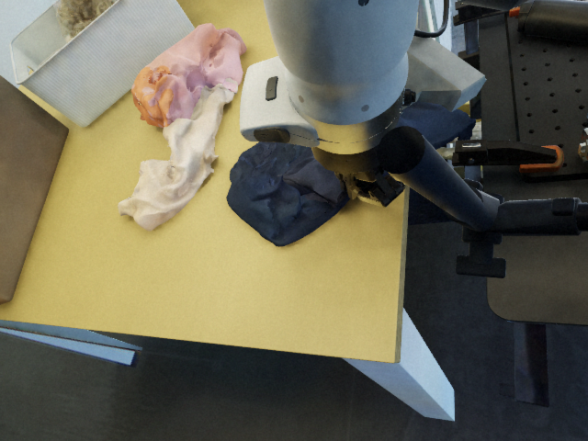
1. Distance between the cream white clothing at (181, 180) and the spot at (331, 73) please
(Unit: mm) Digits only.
472
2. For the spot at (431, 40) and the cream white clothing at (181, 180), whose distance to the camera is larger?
cream white clothing at (181, 180)
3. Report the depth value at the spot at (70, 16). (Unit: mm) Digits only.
962
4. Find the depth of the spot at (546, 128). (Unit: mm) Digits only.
453
